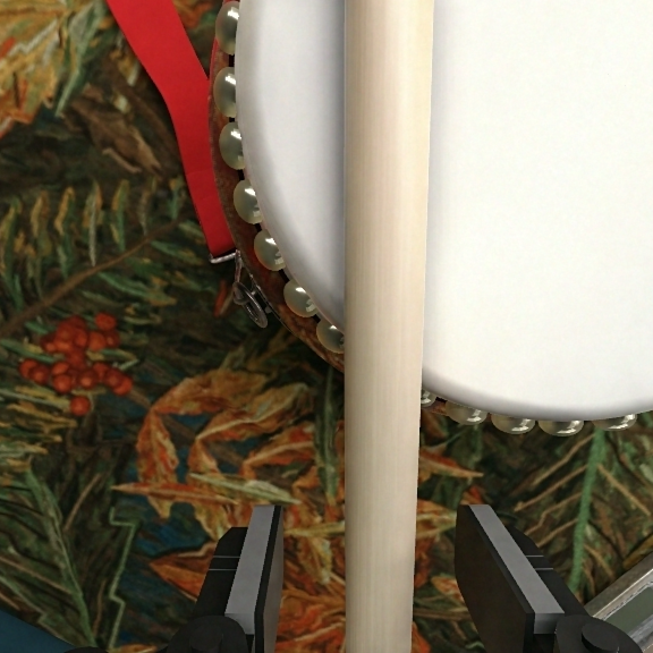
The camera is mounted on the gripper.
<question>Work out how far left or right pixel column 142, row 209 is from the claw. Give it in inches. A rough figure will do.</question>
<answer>Estimate: 4 inches to the left.</answer>
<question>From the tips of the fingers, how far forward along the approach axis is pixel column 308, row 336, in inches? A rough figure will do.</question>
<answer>About 1 inch along the axis.</answer>
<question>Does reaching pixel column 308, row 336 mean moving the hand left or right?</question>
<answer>It's left for pixel column 308, row 336.</answer>
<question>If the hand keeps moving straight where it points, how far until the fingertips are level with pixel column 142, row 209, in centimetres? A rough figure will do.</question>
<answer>11 centimetres along the approach axis.</answer>
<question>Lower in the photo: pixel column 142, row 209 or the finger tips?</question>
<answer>In the photo, the finger tips appear lower than pixel column 142, row 209.</answer>
